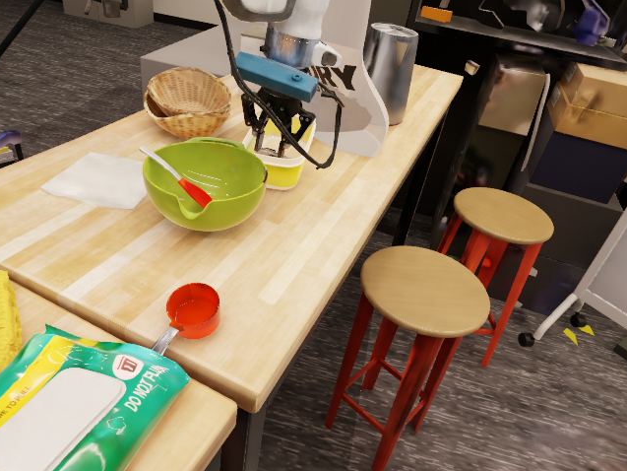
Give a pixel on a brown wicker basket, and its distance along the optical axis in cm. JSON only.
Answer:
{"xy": [212, 97], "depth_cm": 104.0}

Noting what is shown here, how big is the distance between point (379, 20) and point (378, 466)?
167.5 cm

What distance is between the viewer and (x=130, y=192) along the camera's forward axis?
76.7 cm

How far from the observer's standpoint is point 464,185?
7.388 ft

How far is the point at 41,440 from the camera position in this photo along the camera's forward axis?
1.201 ft

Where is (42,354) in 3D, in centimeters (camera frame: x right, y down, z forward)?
(-26.0, 11.4, 43.8)

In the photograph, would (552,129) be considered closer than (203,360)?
No

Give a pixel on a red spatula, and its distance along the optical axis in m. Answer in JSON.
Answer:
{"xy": [197, 195], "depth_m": 0.731}

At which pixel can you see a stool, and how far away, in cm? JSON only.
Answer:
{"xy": [411, 273], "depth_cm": 122.9}

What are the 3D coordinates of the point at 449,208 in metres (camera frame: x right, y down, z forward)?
(0.684, -0.137, 2.333)

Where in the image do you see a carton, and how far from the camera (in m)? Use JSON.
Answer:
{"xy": [612, 96], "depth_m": 1.675}

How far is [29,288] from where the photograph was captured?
58.6 cm

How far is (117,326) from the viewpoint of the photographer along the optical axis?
1.780 ft

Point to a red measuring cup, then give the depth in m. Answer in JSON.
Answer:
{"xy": [195, 313], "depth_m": 0.561}

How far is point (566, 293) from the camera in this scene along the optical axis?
2.094 m

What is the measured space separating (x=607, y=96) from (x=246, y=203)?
1.608 m

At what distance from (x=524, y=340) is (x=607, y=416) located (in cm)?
38.5

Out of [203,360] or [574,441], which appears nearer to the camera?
[203,360]

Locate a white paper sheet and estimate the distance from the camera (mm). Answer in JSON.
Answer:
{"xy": [85, 184], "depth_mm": 766}

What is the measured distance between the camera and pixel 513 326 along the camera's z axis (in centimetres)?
208.9

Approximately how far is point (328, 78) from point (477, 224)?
807mm

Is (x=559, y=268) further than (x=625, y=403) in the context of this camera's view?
Yes

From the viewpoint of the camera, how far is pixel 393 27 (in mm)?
1109
